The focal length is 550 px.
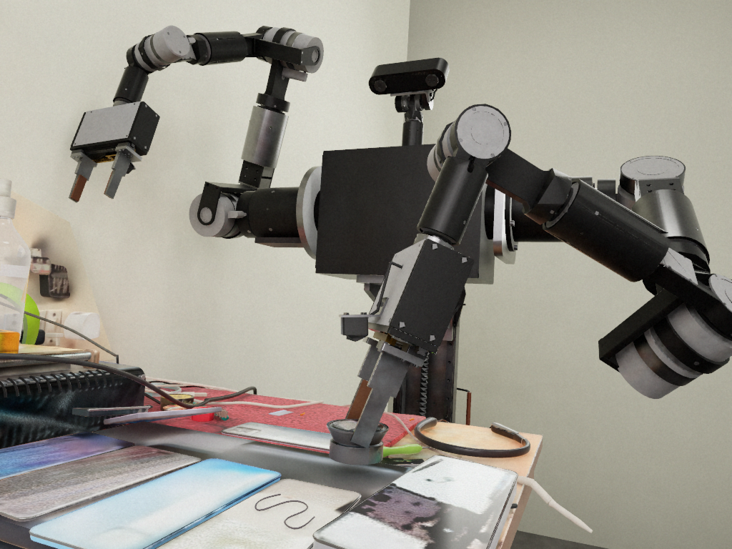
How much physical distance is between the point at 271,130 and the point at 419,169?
0.414m

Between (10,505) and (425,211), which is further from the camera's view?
(425,211)

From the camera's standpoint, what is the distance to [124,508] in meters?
0.361

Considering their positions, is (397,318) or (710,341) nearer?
(397,318)

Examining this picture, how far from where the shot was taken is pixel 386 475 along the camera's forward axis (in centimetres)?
48.4

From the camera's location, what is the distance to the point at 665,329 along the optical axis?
61.0 cm

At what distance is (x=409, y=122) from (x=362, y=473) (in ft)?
2.650

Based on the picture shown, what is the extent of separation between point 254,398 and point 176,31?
2.201ft

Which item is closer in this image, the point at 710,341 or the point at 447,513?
the point at 447,513

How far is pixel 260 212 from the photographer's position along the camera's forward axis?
119.9cm

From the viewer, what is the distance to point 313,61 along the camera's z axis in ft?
4.099

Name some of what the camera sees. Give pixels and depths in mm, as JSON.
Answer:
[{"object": "blue phone", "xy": [58, 455], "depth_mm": 478}, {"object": "grey phone", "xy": [146, 463], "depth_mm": 469}, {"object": "black neckband earphone", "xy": [417, 433], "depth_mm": 747}]

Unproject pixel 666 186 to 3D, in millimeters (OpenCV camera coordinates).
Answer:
(453, -132, 834)

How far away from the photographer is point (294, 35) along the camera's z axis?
4.025 ft

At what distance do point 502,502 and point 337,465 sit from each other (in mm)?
173

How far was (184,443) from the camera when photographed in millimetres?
553

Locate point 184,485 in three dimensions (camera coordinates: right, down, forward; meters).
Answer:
(-0.136, 0.157, 0.414)

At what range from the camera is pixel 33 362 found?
24.62 inches
